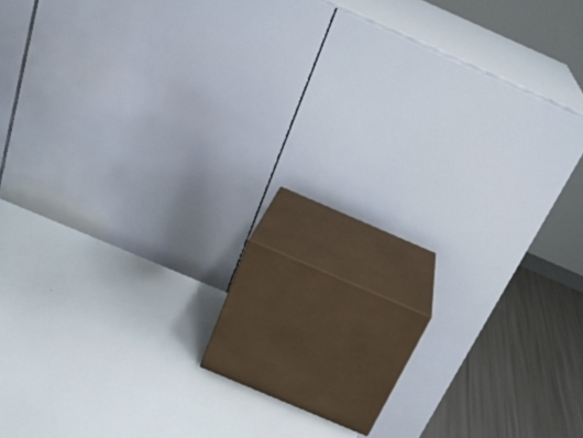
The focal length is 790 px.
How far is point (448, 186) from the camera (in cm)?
124.5
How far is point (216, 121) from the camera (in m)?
1.249
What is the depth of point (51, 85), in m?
1.258
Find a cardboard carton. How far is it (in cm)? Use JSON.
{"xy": [296, 310], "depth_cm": 105.7}
